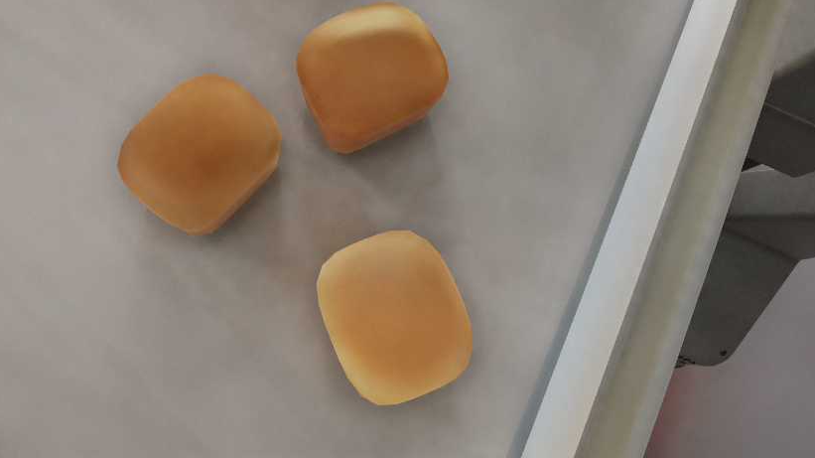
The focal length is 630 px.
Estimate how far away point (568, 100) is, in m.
0.293
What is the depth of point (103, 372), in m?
0.247
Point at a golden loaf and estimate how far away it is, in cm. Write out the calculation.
Pixel: (202, 179)
Endpoints: (145, 206), (255, 97)
Apparent size = √((255 − 145)² + (206 − 97)²) = 155 px
Actual size ≈ 5.5 cm
Distance = focal length × actual size ÷ apparent size = 630 × 5.5 ÷ 155 = 22.4 cm
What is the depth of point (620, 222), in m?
0.273
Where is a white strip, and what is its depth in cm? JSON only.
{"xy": [687, 99], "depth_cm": 27.6}
